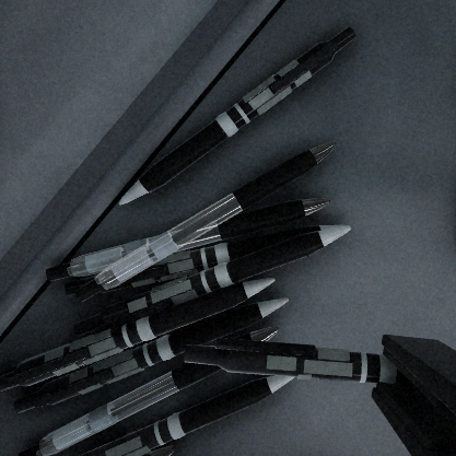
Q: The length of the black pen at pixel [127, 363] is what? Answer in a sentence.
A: Physically, the black pen at pixel [127, 363] is about 0.142 metres in length.
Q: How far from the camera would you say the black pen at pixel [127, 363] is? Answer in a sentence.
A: The black pen at pixel [127, 363] has a depth from the camera of 0.251 metres.
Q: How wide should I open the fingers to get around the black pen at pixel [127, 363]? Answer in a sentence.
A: Side to side, the width of the black pen at pixel [127, 363] is about 0.010 metres.
